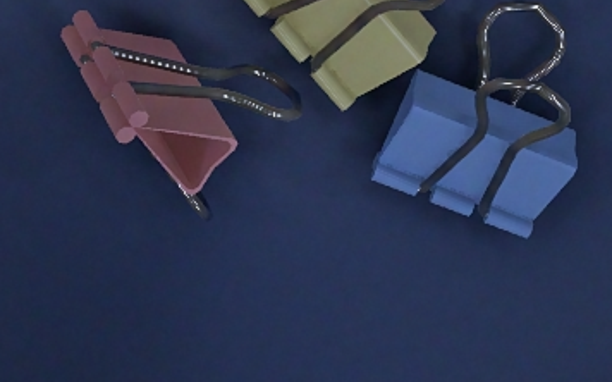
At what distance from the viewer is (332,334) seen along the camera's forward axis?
132mm

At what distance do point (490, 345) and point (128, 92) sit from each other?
0.144 feet

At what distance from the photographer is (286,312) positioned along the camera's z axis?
13.2 cm

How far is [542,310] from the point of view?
132 millimetres

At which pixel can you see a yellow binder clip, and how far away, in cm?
(356, 23), 11.5 cm

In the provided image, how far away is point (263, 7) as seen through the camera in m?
0.118

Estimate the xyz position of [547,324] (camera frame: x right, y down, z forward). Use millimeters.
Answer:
(22, 12, 132)

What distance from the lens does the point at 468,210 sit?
0.124m

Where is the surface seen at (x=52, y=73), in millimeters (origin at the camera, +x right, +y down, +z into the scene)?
(-21, -10, 124)

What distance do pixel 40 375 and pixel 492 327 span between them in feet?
0.135

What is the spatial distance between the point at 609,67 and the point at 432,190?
0.060 ft

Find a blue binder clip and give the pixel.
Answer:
(470, 160)

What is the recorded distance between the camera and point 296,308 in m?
0.132

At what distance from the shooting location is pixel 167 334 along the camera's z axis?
0.132 m

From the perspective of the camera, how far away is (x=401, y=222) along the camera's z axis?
129 mm

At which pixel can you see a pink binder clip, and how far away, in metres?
(165, 110), 0.112 metres
